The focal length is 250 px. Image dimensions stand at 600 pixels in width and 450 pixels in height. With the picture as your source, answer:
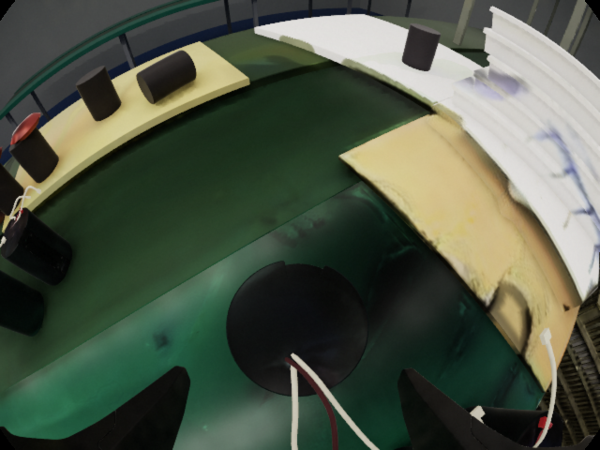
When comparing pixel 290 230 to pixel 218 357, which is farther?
pixel 290 230

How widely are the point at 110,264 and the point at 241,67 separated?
478 millimetres

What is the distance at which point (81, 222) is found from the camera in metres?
0.291

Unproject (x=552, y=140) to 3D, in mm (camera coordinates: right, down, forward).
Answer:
(370, -124, 216)

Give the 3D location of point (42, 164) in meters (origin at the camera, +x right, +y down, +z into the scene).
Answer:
(-0.482, -0.113, 0.279)

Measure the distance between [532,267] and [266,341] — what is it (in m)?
0.343

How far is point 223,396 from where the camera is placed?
178 mm

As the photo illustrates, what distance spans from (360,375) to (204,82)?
52.6cm

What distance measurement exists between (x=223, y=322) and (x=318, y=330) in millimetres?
129

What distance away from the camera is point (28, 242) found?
17.8 centimetres

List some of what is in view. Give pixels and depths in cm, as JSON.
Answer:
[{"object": "white panel", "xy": [540, 217], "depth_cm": 22.1}, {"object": "black cylinder", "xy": [290, 339], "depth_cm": 11.7}, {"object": "tan sheet", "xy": [499, 267], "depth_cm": 23.0}]

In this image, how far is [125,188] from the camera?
32.3 cm

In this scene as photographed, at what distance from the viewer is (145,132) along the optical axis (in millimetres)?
383

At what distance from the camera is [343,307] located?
12.6cm

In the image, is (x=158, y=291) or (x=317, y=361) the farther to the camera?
(x=158, y=291)

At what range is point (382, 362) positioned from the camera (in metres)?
0.195

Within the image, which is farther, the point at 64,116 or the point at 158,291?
the point at 64,116

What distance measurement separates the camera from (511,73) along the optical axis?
214mm
